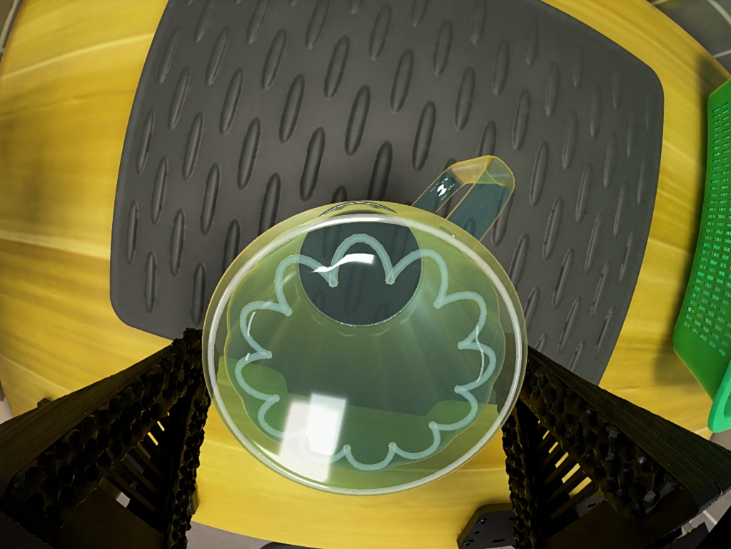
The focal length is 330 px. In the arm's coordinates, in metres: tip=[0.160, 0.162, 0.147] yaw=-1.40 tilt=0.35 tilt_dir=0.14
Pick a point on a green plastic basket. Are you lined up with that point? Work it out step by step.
Green plastic basket: pixel (712, 364)
Where the gripper would land: (355, 279)
Gap right in the picture ≈ 0.283 m
Gap up in the picture ≈ -0.051 m
Picture right, in the arm's axes = (cos(yaw), sin(yaw)) = (cos(-1.40), sin(-1.40)) = (0.170, -0.985)
Picture up, in the arm's axes = (-sin(yaw), cos(yaw)) = (0.985, 0.170)
Move = gap right × picture right + gap up × picture up = 0.283 × (0.170, -0.985) + (-0.051) × (0.985, 0.170) = (-0.002, -0.287) m
Goal = tip + move = (0.160, 0.162) + (-0.002, -0.287) = (0.158, -0.125) m
Distance to move = √((-0.002)² + (-0.287)²) = 0.287 m
Lined up (within 0.02 m)? 0.287 ≥ 0.02, so no
